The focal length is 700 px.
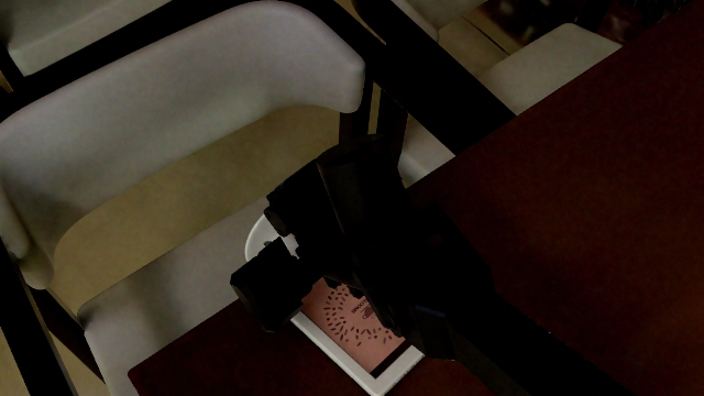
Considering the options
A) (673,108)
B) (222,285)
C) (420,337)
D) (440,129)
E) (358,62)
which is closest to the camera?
(420,337)

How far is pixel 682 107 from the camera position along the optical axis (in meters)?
0.819

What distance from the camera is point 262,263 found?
59.7cm

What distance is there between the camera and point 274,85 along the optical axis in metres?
1.123

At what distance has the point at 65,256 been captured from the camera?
5.644 feet

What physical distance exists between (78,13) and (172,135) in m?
0.822

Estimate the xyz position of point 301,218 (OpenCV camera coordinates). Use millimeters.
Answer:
(-41, 17, 574)

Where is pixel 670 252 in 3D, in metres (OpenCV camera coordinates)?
(0.316, 0.054, 0.691)

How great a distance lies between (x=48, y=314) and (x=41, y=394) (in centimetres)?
30.6

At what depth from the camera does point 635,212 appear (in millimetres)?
725

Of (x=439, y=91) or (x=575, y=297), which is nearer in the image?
(x=575, y=297)

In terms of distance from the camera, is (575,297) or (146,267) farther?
(146,267)

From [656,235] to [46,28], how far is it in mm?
1491

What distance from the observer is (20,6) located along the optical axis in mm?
1720

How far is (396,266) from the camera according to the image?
1.592ft

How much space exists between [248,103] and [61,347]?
81.4cm

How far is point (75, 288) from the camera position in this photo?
5.435ft

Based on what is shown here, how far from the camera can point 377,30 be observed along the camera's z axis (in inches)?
42.14

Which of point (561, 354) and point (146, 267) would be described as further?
point (146, 267)

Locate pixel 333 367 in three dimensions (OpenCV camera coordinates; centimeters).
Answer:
(-1.7, 15.5, 63.7)

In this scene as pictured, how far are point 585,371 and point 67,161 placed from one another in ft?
2.724

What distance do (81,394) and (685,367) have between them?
1.256m

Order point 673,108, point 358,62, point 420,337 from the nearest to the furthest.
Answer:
1. point 420,337
2. point 673,108
3. point 358,62
